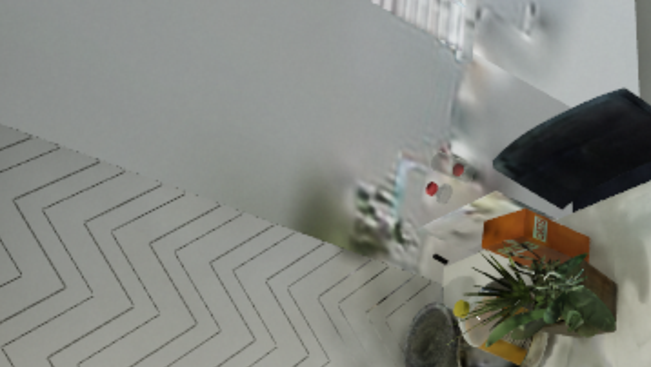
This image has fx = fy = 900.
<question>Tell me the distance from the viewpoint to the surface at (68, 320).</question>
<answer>1.91 m.</answer>
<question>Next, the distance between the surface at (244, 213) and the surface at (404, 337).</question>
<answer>Roughly 0.54 m.</answer>
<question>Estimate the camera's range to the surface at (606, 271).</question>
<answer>Around 1.98 m.</answer>
